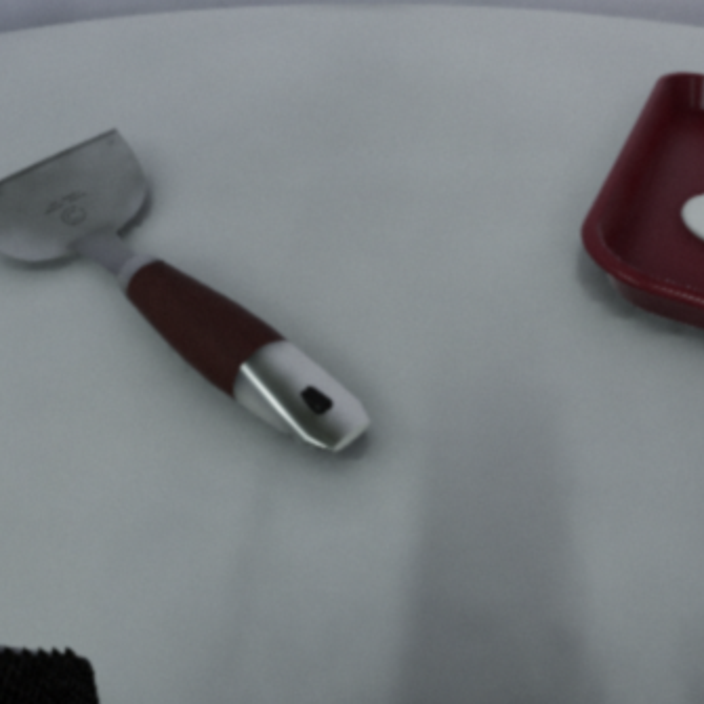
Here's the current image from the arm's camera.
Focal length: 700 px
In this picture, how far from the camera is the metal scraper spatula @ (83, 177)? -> 30.9 cm
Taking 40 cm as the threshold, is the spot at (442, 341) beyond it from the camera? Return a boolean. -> False
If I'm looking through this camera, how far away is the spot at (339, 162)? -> 33.5 cm
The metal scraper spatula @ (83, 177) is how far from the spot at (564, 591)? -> 27.3 cm
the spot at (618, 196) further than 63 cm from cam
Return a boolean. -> False
